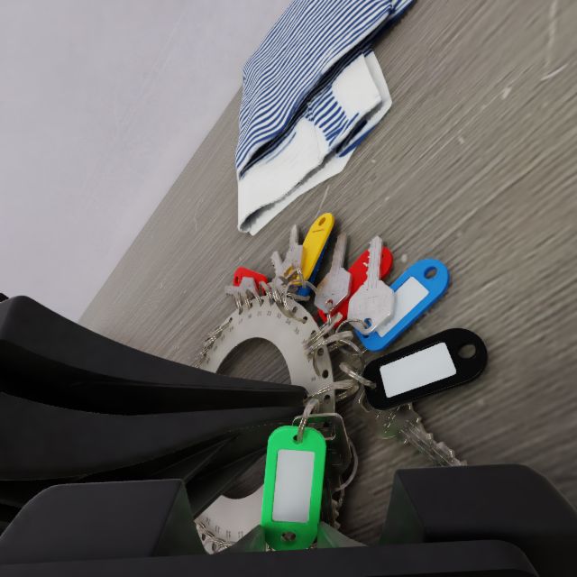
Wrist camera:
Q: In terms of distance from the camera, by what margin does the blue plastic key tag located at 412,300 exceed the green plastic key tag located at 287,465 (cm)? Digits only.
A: 2.1
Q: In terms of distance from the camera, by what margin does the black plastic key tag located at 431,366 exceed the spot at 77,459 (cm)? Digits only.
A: 3.5
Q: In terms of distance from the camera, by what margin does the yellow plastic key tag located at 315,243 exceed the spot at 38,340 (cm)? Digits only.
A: 9.8
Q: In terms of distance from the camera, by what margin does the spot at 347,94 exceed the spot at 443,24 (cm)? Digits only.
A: 3.3
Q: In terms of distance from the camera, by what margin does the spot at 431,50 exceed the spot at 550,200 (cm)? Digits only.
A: 8.2
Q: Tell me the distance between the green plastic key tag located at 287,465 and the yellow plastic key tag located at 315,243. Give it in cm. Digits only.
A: 12.2
